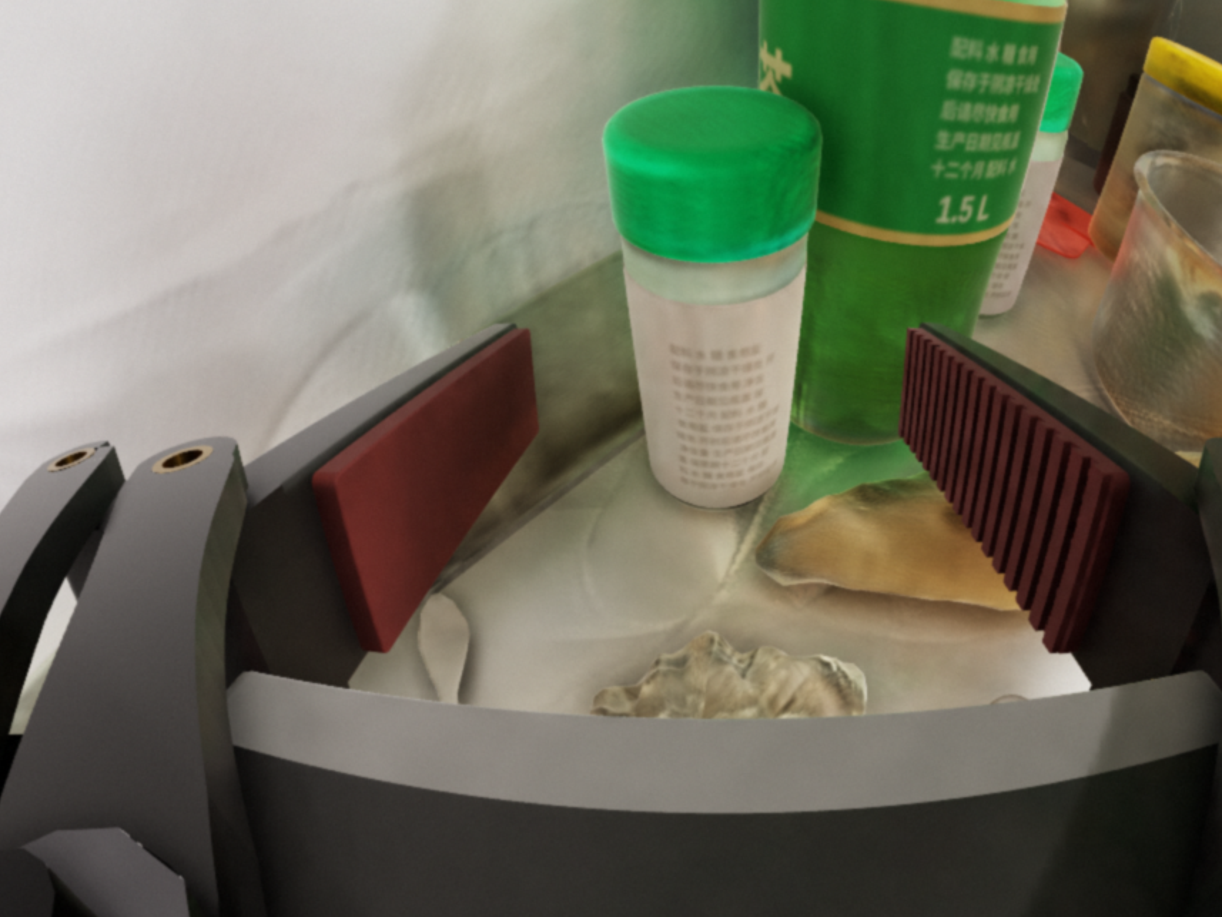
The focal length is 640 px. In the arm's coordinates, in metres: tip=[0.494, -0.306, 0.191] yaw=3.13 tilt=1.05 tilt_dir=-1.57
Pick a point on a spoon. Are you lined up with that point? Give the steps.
Spoon: pixel (438, 645)
Going straight down, the gripper lands at: (718, 638)
Error right in the image ≈ -0.111 m
Error up in the image ≈ -0.010 m
Image right, in the arm's axes = (cos(yaw), sin(yaw)) = (cos(3.13), sin(3.13)) = (-1.000, 0.012)
Image up, in the arm's axes = (-sin(yaw), cos(yaw)) = (-0.012, -1.000)
Move = error right * image right + error up * image up = -0.111 * (-1.000, 0.012) + (-0.010) * (-0.012, -1.000) = (0.111, 0.009) m
Target = tip + move = (0.494, -0.306) + (0.111, 0.009) = (0.605, -0.297) m
Distance to move = sqrt(0.111^2 + 0.009^2) = 0.111 m
Lined up (within 0.02 m)? 0.111 >= 0.02, so no
